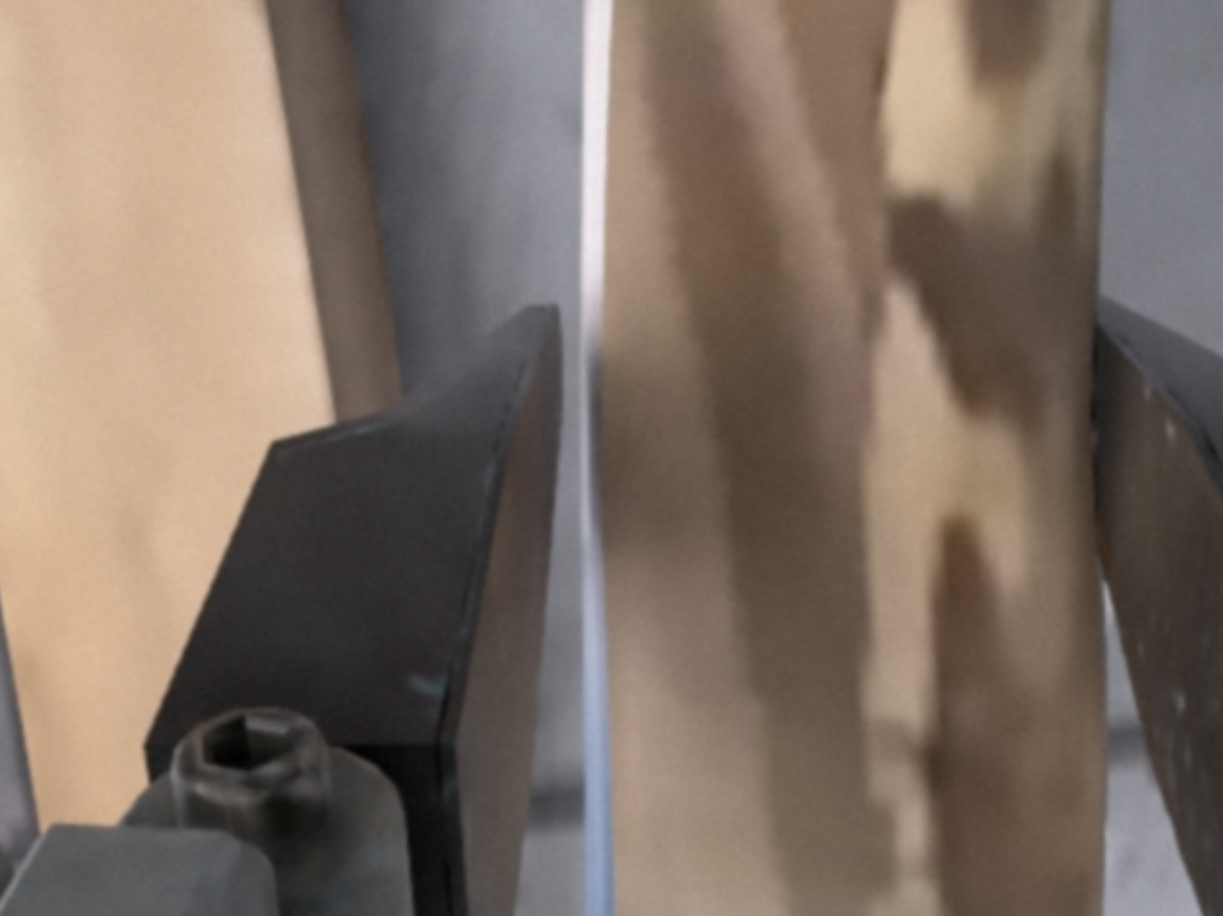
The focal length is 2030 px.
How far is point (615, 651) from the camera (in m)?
0.125
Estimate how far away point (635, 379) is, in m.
0.121
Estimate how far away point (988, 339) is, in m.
0.120
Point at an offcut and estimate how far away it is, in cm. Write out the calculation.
Location: (904, 594)
Edge pixels: (581, 386), (1094, 391)
Apparent size = √((1094 - 581)² + (391 - 386)²) = 513 px
Real size ≈ 3.1 cm
Depth = focal length × real size / apparent size = 2030 × 3.1 / 513 = 12.3 cm
